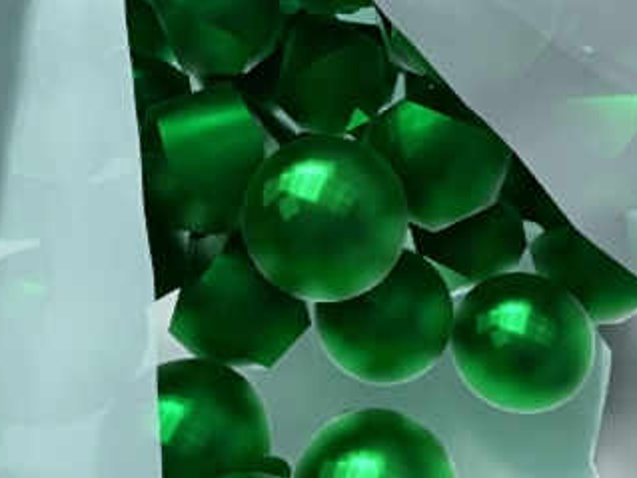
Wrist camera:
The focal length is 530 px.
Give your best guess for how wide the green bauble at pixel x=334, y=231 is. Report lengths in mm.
36 millimetres

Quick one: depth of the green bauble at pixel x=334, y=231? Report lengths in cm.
10.5 centimetres

